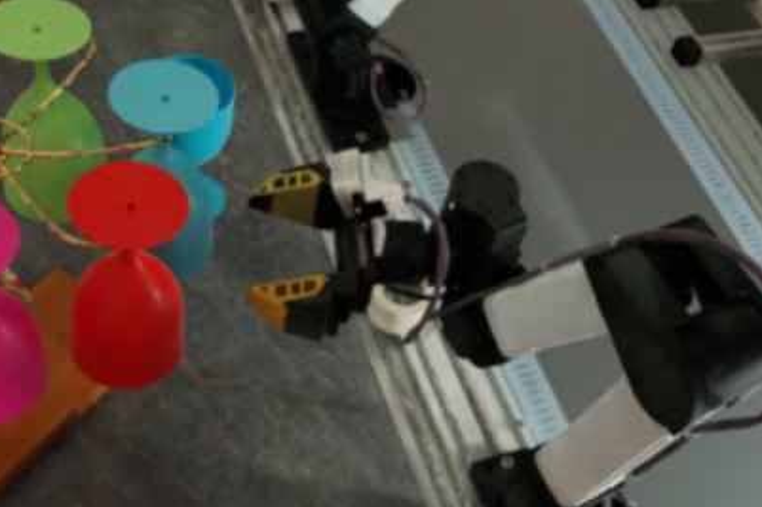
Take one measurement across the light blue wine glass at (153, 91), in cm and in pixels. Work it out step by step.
Physical span ≈ 7.4 cm
Edges: (118, 74), (208, 119)
Apparent span = √((208 - 118)² + (119 - 74)²) = 101 px
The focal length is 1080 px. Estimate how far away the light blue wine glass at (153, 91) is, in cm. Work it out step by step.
Distance from the camera = focal length × physical span / apparent span = 1080 × 7.4 / 101 = 79.1 cm
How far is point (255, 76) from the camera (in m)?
1.28
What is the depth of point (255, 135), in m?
1.22
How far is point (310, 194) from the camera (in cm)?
92.5
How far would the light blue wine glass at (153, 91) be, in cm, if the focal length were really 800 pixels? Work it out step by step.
Distance from the camera = focal length × physical span / apparent span = 800 × 7.4 / 101 = 58.6 cm
